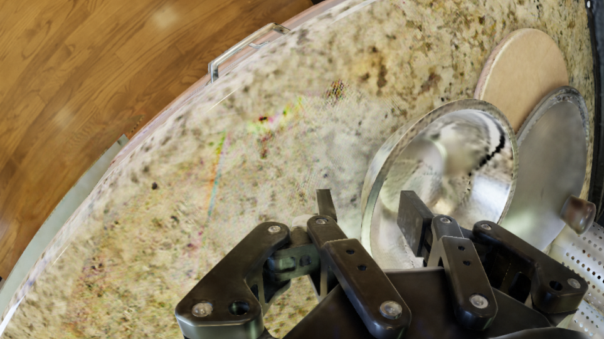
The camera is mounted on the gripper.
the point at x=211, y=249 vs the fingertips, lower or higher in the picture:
lower
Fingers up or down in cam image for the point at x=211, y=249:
down
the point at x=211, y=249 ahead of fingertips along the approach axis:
0.9 cm
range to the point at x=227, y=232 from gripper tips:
8.7 cm
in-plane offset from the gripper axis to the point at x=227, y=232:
left: 8.3 cm; down: 2.3 cm
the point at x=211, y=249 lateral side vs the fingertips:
left
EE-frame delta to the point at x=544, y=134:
right: 19.7 cm; up: 3.6 cm; forward: 7.8 cm
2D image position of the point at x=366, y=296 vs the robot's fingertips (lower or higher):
lower
